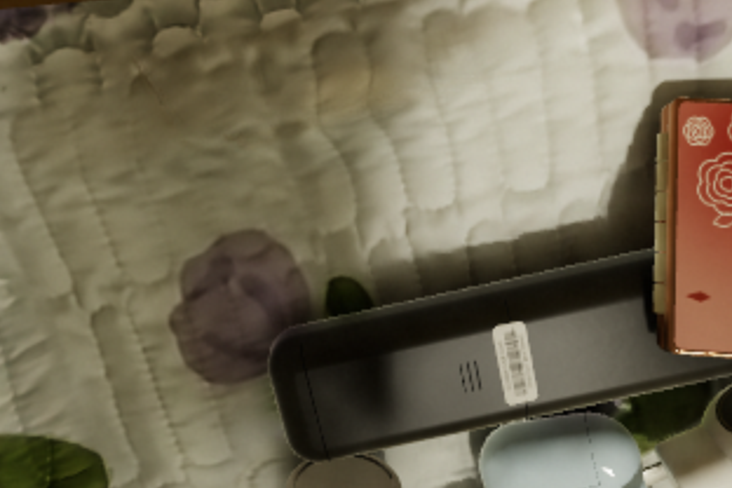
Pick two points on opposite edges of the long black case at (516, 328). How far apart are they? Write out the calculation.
Real size ≈ 4.1 cm
Opposite edges: (506, 279), (536, 417)
Size in pixels = √((536 − 506)² + (417 − 279)²) = 141 px
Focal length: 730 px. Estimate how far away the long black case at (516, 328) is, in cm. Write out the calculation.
Depth = focal length × real size ÷ size in pixels = 730 × 4.1 ÷ 141 = 21.2 cm
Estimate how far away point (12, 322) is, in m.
0.212
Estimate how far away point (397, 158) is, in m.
0.216
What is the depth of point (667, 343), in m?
0.195
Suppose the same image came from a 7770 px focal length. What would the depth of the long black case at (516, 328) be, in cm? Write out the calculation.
Depth = focal length × real size ÷ size in pixels = 7770 × 4.1 ÷ 141 = 225.9 cm
